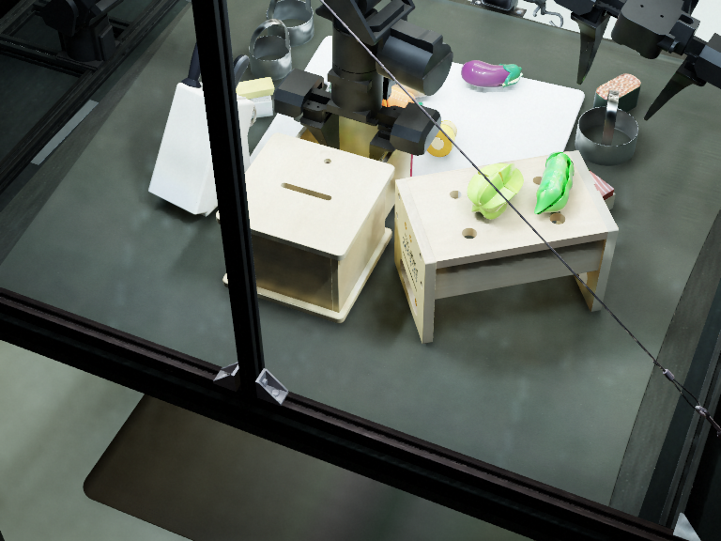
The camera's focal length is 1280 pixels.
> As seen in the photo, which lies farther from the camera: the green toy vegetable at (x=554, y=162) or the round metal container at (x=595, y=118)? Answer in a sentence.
My answer is the round metal container.
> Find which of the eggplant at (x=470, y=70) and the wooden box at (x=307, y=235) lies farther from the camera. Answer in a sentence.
The eggplant is further away.
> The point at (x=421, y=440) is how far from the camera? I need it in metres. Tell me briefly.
About 1.28m.
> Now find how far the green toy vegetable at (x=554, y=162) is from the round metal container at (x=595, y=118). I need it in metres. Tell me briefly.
About 0.29m apart.
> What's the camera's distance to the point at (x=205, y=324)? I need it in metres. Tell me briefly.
Around 1.41m.
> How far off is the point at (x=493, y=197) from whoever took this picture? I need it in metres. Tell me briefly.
Roughly 1.31m from the viewpoint.
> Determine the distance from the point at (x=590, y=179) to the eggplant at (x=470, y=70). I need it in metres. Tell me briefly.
approx 0.33m
